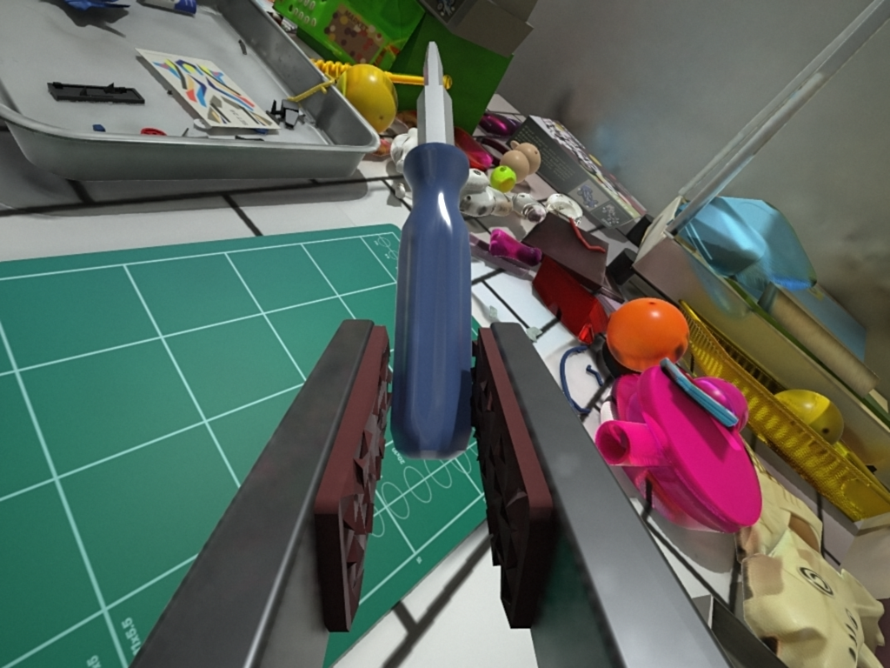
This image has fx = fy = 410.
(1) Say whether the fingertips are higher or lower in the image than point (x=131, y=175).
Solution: Lower.
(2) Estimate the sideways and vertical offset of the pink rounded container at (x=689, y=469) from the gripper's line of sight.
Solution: 16.3 centimeters right and 14.7 centimeters down.
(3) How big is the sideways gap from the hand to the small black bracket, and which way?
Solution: 12.4 centimeters left.
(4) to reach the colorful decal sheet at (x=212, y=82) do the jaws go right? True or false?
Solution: False.
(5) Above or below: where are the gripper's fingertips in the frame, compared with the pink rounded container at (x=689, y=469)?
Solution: Above.
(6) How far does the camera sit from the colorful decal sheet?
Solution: Approximately 34.9 centimeters.
